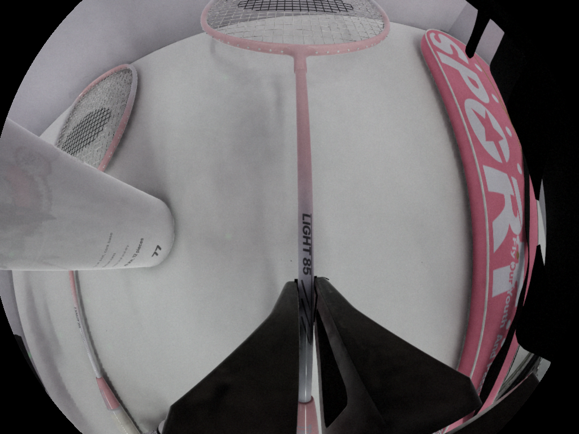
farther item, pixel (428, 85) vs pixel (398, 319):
Pixel (428, 85).
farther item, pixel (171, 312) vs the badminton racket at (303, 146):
Pixel (171, 312).
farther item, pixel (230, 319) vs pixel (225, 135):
Pixel (225, 135).
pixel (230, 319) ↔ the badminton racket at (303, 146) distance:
142 millimetres.
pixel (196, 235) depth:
162 millimetres.
